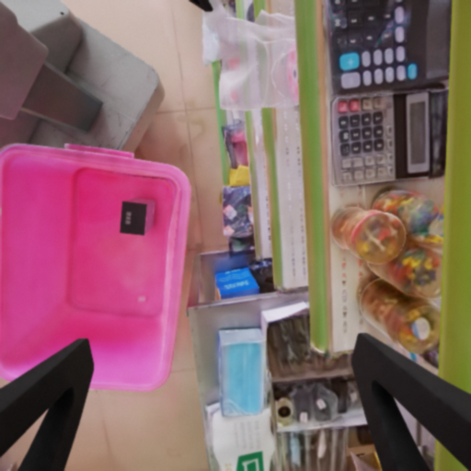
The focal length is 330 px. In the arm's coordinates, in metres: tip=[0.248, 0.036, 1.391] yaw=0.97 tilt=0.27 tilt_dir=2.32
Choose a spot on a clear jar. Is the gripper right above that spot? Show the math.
Clear jar: at (385, 231)
Where the gripper would land: (204, 187)
Gap right in the image ~ 0.203 m
Gap up in the image ~ -0.002 m
Image right, in the arm's axes = (cos(yaw), sin(yaw)) = (cos(0.97), sin(0.97)) = (0.565, 0.825)
Image up, in the arm's axes = (-sin(yaw), cos(yaw)) = (-0.825, 0.565)
Move = gap right * image right + gap up * image up = 0.203 * (0.565, 0.825) + (-0.002) * (-0.825, 0.565) = (0.116, 0.166) m
Goal = tip + move = (0.248, 0.036) + (0.116, 0.166) = (0.364, 0.202) m
Distance to move = sqrt(0.116**2 + 0.166**2) = 0.203 m
Lined up (within 0.02 m)? 0.203 >= 0.02, so no
